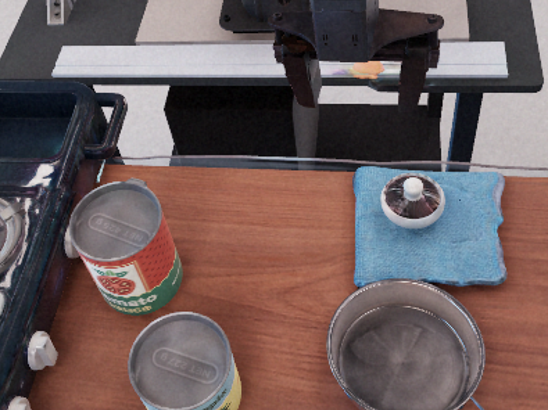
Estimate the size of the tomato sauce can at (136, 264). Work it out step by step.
Real span ≈ 10.2 cm
Edge pixels: (98, 187), (159, 308)
Apparent span = √((159 − 98)² + (308 − 187)²) = 136 px
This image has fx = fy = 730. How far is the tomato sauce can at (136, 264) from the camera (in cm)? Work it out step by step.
Depth = focal length × real span / apparent span = 730 × 10.2 / 136 = 54.7 cm
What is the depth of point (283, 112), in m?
0.92
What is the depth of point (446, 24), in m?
0.68
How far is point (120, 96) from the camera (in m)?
0.64
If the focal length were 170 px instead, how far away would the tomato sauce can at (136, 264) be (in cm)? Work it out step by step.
Depth = focal length × real span / apparent span = 170 × 10.2 / 136 = 12.7 cm
